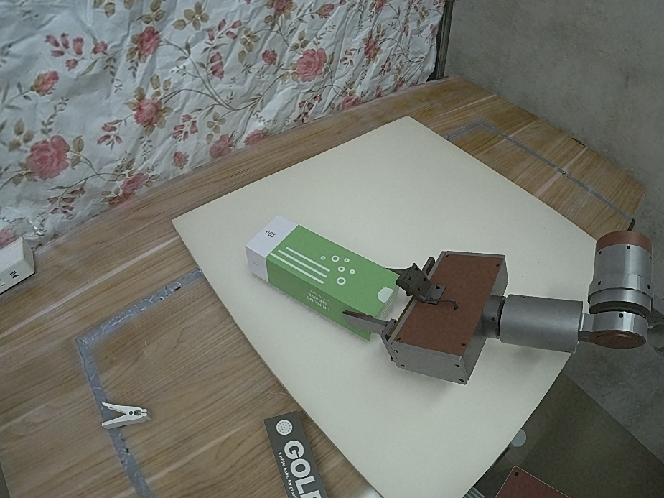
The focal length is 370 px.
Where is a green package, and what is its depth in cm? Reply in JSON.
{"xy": [292, 249], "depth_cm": 49.7}
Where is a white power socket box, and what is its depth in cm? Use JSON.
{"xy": [9, 263], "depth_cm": 47.7}
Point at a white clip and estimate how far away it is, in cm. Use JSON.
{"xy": [143, 416], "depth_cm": 37.8}
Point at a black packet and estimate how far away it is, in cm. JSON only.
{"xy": [288, 430], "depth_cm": 37.1}
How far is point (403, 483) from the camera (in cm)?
35.2
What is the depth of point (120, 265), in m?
0.558
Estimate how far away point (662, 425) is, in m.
0.948
